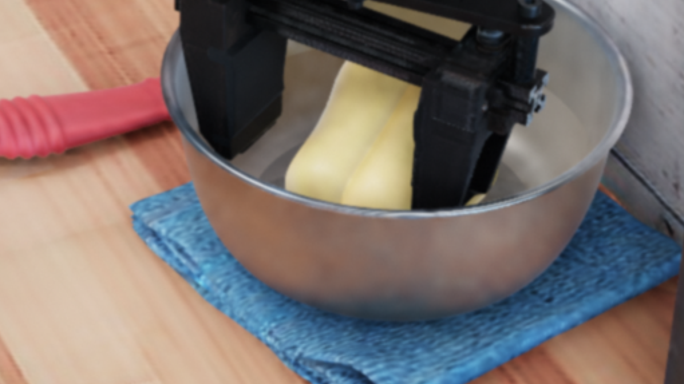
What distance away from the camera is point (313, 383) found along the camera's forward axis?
58.0 centimetres

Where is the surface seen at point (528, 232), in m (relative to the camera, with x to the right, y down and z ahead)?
(0.045, 0.010, 0.568)

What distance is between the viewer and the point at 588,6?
0.627m

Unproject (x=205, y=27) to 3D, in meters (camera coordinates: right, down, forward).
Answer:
(-0.033, -0.040, 0.574)

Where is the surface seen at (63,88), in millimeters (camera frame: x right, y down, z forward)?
(-80, -29, 677)

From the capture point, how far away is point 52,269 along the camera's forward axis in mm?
614

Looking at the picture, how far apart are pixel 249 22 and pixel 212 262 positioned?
0.221 feet

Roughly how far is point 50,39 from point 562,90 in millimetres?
160

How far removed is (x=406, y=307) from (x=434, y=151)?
0.043 m

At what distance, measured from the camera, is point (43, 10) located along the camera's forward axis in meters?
0.708

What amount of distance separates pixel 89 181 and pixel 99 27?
7.4cm

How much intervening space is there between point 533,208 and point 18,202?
15.1cm

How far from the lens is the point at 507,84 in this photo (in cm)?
54.7

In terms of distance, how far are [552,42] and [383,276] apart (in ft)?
0.328

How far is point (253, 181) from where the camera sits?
0.556 metres

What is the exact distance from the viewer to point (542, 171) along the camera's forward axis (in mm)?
634

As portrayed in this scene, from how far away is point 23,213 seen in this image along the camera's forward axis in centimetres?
63.2

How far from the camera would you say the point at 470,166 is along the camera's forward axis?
556 millimetres
